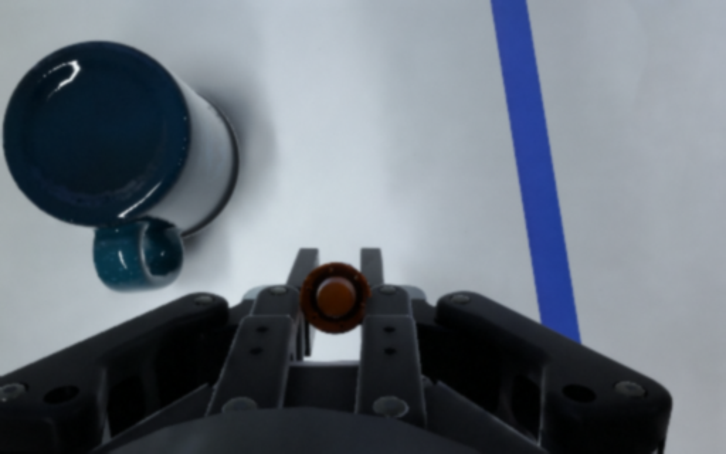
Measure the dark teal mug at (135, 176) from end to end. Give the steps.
Physical size ≈ 12.6 cm
Edge pixels: (16, 86), (203, 228)
Size in the image = √((203 − 16)² + (228 − 86)²) = 235 px
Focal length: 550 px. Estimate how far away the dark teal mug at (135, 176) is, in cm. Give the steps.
Distance = focal length × physical size ÷ size in the image = 550 × 12.6 ÷ 235 = 29.5 cm
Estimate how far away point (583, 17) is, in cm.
37.1
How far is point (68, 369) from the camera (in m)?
0.110
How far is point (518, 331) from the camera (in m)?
0.126
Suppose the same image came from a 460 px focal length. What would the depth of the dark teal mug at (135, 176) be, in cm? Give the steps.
Distance = focal length × physical size ÷ size in the image = 460 × 12.6 ÷ 235 = 24.7 cm
